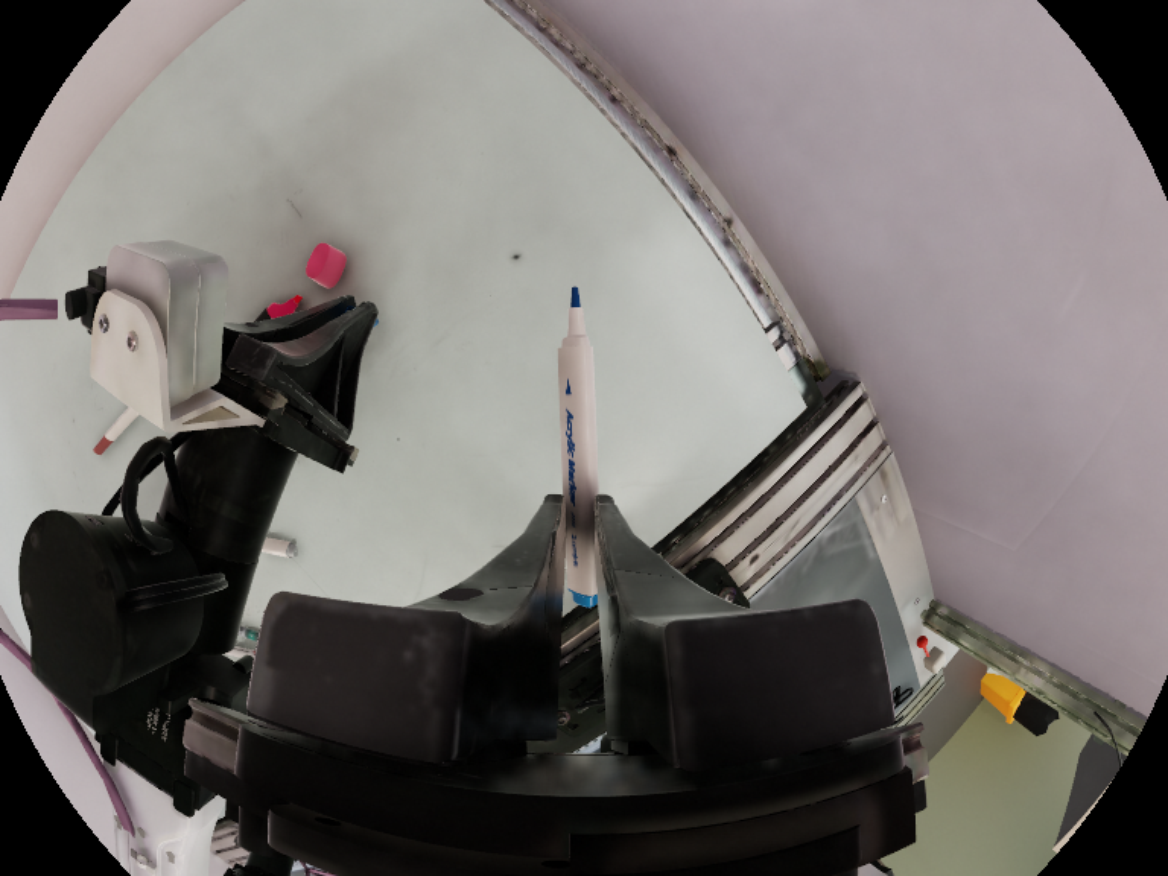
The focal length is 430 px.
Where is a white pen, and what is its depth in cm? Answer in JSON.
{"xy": [569, 371], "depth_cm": 14.0}
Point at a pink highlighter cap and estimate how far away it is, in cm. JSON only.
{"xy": [317, 268], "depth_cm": 23.3}
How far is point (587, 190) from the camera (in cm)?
28.8
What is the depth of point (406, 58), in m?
0.240
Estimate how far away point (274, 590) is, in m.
0.287
